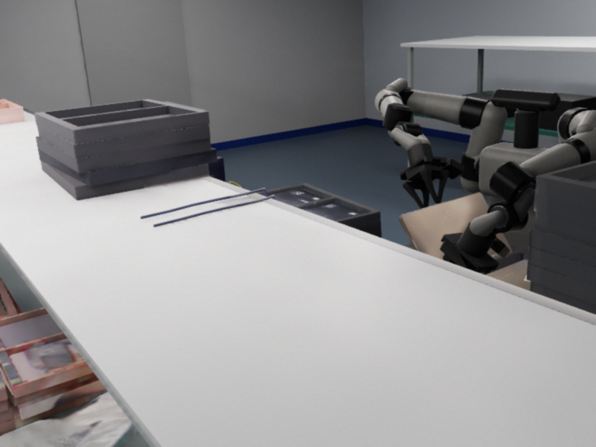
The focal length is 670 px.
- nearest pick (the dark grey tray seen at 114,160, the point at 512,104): the dark grey tray seen at 114,160
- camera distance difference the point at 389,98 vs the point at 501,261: 25 cm
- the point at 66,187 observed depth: 150 cm
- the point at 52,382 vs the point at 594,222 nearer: the point at 594,222
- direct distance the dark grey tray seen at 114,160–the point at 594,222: 95 cm
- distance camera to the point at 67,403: 165 cm
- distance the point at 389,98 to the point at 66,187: 83 cm
